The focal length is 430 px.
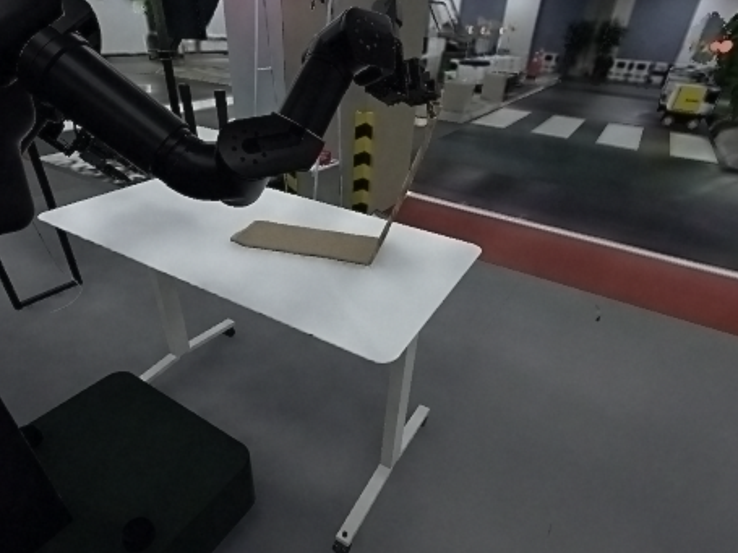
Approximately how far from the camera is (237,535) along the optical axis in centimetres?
125.6

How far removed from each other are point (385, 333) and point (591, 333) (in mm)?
1812

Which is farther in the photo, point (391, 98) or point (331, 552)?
point (331, 552)

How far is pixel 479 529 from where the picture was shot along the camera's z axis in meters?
1.32

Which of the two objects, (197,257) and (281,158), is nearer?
(281,158)

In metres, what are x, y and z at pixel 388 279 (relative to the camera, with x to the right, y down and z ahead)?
(0.047, 0.010, 1.077)

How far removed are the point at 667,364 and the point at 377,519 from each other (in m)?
1.66

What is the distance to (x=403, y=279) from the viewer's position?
1081 mm

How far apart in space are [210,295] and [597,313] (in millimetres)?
2175

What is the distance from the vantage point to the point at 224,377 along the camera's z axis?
1.84 meters

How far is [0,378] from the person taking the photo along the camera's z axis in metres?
1.75

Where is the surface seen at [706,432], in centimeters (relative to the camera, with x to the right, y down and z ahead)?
(136.5, 63.4, 173.8)

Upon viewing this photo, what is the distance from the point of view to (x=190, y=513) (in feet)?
3.27

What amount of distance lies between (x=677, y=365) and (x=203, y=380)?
2.22 meters

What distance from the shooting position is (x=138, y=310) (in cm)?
221.4

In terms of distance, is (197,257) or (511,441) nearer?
(197,257)

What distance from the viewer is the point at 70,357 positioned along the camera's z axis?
1880 millimetres
